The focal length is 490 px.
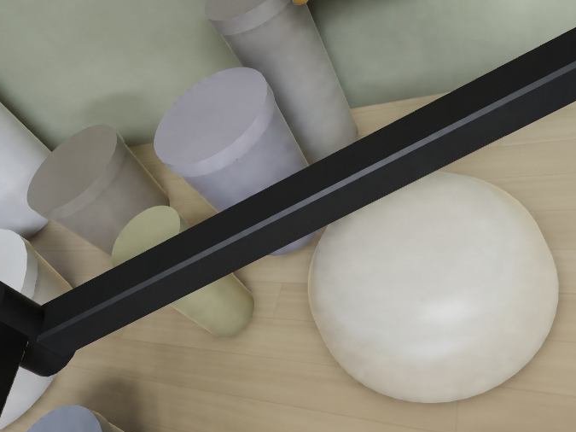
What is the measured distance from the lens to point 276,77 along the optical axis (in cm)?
43.7

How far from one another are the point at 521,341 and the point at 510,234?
0.229ft

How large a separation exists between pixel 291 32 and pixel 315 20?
0.078 metres

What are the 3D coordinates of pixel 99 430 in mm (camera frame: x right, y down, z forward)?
(-141, 161, 363)

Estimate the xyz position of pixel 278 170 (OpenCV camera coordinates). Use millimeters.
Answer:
(-8, -38, 406)

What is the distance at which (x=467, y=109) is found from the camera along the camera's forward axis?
21.0cm

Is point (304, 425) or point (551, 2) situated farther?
point (551, 2)

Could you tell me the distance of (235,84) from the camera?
409mm

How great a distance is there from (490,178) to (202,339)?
30.0 cm

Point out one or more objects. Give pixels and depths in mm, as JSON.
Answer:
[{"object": "upturned pale bowl", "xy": [398, 323], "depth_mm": 321}, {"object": "tub", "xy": [77, 200], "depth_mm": 495}]

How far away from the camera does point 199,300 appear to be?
15.66 inches

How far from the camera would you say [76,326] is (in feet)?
0.769

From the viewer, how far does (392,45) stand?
0.479 m

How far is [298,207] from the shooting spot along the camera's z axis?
21.8 centimetres

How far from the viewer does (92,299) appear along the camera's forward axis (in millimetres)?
234

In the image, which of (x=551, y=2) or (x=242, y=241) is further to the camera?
(x=551, y=2)

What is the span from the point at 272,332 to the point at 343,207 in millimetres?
238

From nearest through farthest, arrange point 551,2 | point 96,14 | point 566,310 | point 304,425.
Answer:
point 566,310 < point 304,425 < point 551,2 < point 96,14
